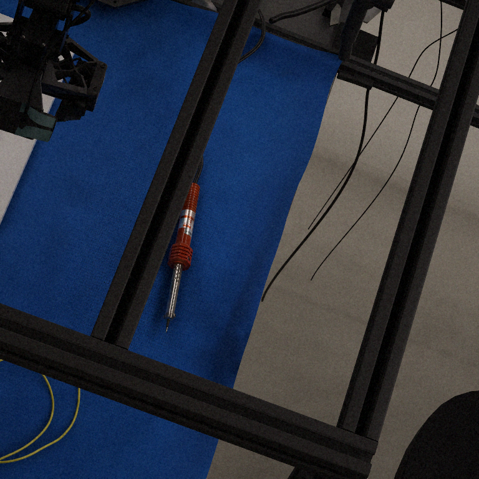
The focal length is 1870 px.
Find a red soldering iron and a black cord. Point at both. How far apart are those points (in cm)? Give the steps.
Red soldering iron: pixel (178, 261), depth ~ 211.2 cm
Black cord: pixel (244, 56), depth ~ 226.8 cm
Offset across the image ~ 25.8 cm
Depth offset = 226.8 - 211.2 = 15.6 cm
Total distance = sqrt(offset across the image**2 + depth offset**2) = sqrt(25.8**2 + 15.6**2) = 30.1 cm
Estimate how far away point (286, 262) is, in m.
2.825
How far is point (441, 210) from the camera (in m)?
1.008
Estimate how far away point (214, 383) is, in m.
0.927
